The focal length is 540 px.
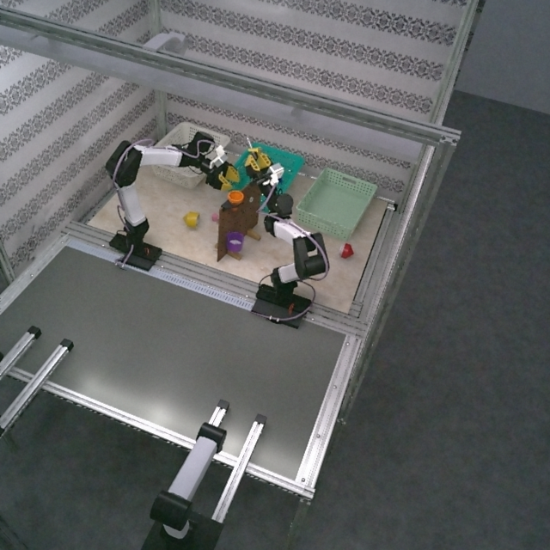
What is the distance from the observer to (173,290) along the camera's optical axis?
1.983 metres

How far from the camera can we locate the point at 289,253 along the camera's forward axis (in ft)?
7.095

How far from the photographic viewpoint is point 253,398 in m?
1.715

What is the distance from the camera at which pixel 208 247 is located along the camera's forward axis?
214.1 cm

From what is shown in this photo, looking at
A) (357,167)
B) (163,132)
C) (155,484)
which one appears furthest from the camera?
(163,132)

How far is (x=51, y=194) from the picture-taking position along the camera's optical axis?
1993 mm

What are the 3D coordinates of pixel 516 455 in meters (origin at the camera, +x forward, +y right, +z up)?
(2.511, 1.125, -0.840)

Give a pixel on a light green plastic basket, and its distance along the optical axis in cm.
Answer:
(332, 206), 237.5 cm

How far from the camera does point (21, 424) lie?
94.27 inches

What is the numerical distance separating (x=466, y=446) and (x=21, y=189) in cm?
218.0

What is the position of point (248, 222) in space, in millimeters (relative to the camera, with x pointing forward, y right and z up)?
(2155, -105, 212)

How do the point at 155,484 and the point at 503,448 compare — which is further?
the point at 503,448

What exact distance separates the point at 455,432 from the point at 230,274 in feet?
4.477

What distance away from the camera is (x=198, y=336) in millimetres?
1856

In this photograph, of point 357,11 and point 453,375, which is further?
point 453,375

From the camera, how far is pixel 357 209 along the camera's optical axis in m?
2.378

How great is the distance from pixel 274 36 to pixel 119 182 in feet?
2.962

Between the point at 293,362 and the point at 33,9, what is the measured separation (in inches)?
53.68
